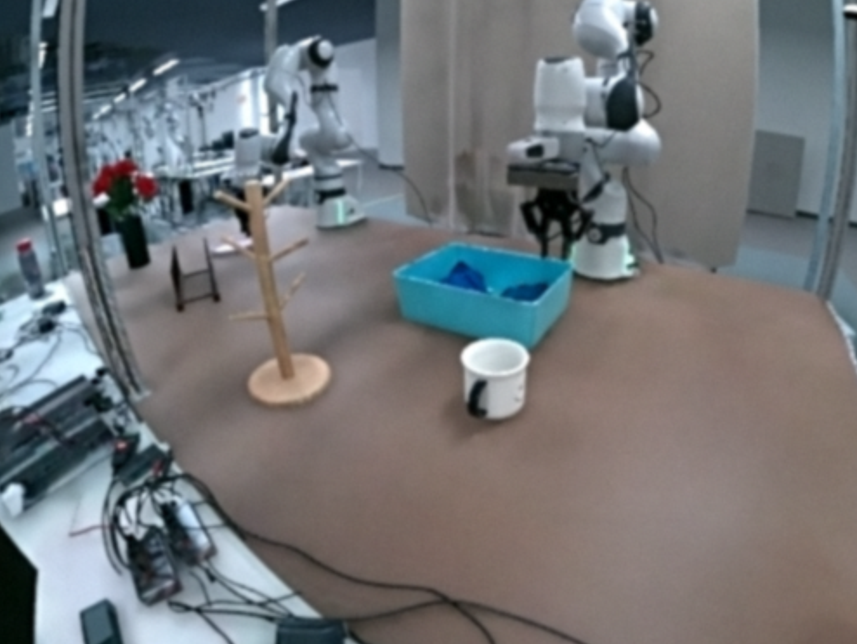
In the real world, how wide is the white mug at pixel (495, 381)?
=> Just about 0.084 m.
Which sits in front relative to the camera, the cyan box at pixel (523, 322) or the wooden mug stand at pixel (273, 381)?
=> Pretty sure it's the wooden mug stand.
